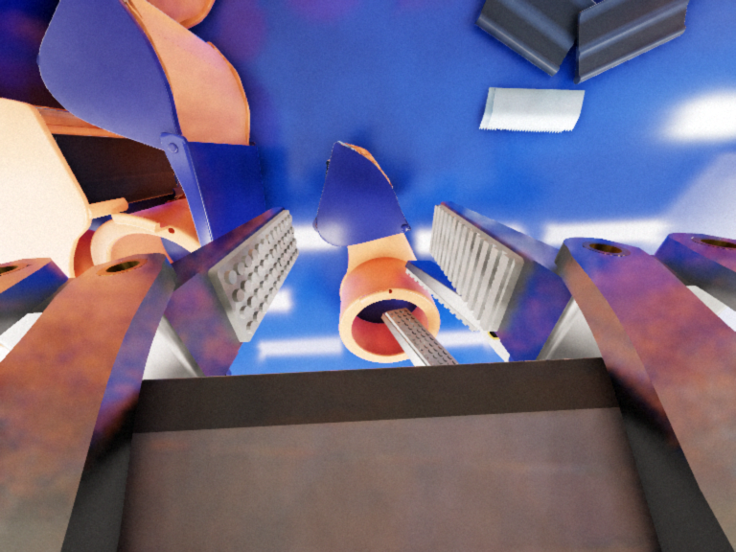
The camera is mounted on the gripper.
<question>Should the jaws be shifted right to match up with the small black ridged plate near x=627, y=24? Reply YES or NO.</question>
<answer>YES</answer>
<question>Should the jaws be shifted right to match up with the serrated tape dispenser blade? Reply YES or NO.</question>
<answer>YES</answer>
<question>Should the jaws be shifted right to match up with pixel x=351, y=341? Reply YES or NO.</question>
<answer>NO</answer>
<question>Should the jaws be shifted right to match up with pixel x=20, y=43? Reply YES or NO.</question>
<answer>NO</answer>
<question>Should the jaws be shifted right to match up with pixel x=405, y=112? Reply YES or NO.</question>
<answer>YES</answer>
<question>Quick check: fingertips to the small black ridged plate near x=627, y=24, along the approach axis, how far (mm)? Leave out the unit.</question>
<answer>60</answer>
